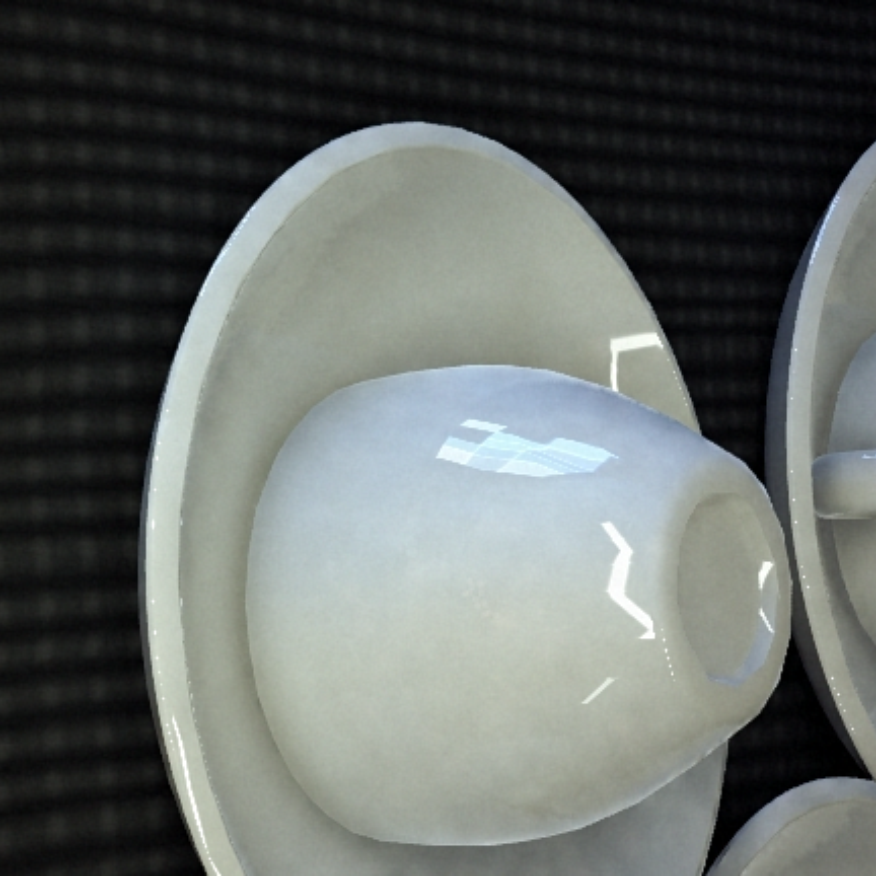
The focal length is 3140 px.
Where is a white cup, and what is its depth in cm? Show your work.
Position in the image: (404, 670)
Endpoints: (245, 605), (790, 605)
Apparent size = 790 − 245 = 545 px
Physical size ≈ 6.7 cm
Distance = focal length × physical size ÷ apparent size = 3140 × 6.7 ÷ 545 = 38.6 cm
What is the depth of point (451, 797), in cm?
37.9
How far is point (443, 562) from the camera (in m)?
0.369
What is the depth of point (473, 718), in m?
0.370
